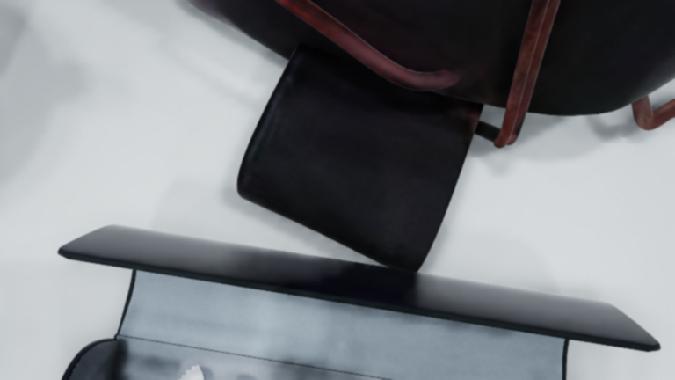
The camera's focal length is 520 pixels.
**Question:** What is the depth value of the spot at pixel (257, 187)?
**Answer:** 7 in or so.

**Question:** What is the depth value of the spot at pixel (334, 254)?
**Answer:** 8 in or so.

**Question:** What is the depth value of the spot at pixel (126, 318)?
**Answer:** 8 in or so.

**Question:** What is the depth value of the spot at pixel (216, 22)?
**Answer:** 9 in or so.

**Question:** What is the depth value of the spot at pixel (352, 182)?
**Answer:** 6 in or so.

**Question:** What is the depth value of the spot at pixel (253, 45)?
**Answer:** 8 in or so.

